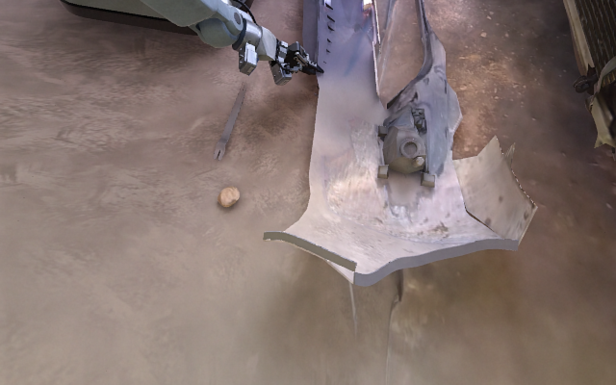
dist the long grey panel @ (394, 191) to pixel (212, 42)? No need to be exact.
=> 55 centimeters
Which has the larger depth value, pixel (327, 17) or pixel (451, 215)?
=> pixel (327, 17)
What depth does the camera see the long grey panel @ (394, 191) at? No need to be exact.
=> 96 centimeters
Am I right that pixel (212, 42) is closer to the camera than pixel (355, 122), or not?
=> yes
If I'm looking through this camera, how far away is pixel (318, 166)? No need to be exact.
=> 97 centimeters
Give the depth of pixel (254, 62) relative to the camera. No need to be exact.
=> 89 centimeters
